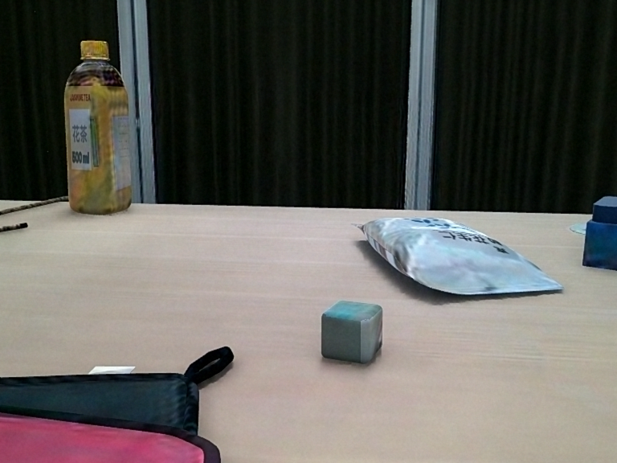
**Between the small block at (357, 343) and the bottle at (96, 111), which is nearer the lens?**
small block

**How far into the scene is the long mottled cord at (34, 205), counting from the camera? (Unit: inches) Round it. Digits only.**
30

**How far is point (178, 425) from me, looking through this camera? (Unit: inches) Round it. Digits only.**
9

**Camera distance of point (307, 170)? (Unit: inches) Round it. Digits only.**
46

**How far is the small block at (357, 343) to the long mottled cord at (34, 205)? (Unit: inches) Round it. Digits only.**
24

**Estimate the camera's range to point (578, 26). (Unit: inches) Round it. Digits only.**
37

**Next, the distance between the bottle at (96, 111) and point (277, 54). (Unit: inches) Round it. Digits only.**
20

